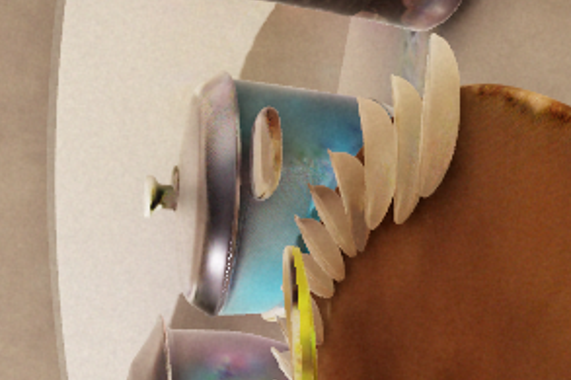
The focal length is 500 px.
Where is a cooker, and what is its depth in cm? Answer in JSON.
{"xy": [199, 234], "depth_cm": 40.3}
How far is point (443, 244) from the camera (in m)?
0.23
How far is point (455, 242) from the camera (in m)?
0.22
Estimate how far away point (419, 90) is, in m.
0.50
